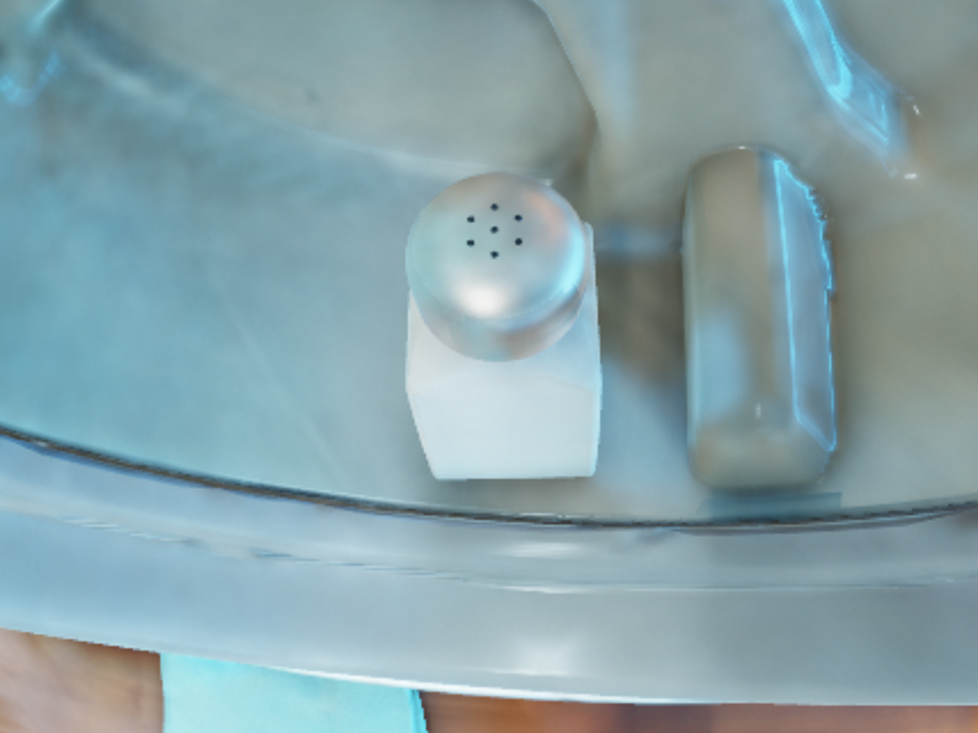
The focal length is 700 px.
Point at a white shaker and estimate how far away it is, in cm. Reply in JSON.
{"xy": [493, 289], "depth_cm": 8.5}
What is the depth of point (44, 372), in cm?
11.7
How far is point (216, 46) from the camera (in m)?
0.132
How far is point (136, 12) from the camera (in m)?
0.119
